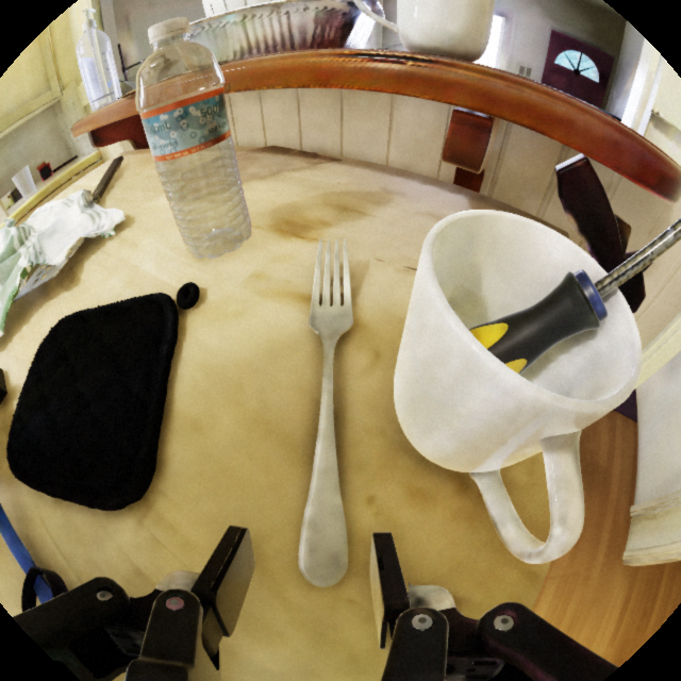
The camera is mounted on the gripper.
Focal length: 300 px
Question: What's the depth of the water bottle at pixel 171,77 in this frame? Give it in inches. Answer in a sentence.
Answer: Its depth is about 4.2 inches.

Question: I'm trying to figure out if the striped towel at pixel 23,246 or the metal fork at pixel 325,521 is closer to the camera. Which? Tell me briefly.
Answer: Closer: the metal fork

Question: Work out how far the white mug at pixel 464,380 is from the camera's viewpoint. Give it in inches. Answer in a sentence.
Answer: The depth is 2.7 inches.

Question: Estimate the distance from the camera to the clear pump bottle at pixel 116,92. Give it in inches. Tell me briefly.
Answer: Maybe 13.4 inches.

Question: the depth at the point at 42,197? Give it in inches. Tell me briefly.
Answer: Looks like 22.5 inches.

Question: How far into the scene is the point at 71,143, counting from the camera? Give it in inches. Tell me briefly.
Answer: Somewhere near 29.6 inches.

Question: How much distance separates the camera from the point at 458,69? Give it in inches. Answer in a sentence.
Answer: It's 5.5 inches away.

